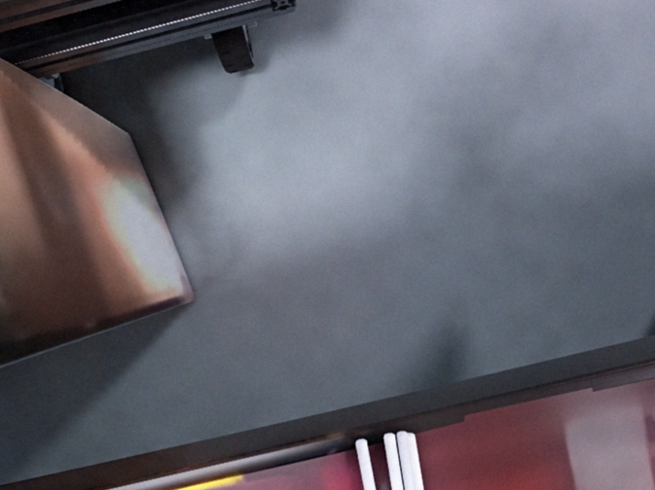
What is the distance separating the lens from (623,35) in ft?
2.61

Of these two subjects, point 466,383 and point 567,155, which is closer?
point 466,383

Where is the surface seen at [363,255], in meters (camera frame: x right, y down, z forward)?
(0.060, 0.020, 0.784)

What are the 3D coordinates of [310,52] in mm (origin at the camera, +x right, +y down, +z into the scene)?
(-29, -313, 791)

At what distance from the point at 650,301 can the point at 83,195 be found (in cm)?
87.7

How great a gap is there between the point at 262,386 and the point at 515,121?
2.020 feet

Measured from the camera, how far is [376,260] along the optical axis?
784 millimetres

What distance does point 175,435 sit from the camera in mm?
773

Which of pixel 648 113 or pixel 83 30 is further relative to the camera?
pixel 648 113

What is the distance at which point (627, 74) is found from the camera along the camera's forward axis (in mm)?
795

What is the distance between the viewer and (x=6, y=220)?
0.39m

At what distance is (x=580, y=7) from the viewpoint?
2.614 ft

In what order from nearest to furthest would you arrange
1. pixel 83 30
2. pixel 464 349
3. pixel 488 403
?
1. pixel 488 403
2. pixel 83 30
3. pixel 464 349

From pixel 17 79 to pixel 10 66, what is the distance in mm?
13

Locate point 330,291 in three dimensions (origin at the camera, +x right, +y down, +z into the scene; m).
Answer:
(0.004, 0.082, 0.782)

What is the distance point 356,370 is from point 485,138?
1.458 ft

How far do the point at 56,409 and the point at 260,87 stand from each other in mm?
663

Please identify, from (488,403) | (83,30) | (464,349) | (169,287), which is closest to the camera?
(488,403)

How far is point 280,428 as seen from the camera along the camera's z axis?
0.497 ft

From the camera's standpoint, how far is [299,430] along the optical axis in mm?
146

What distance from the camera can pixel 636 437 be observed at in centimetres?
13.8

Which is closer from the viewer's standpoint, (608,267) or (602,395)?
(602,395)

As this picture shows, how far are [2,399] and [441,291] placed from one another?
795mm
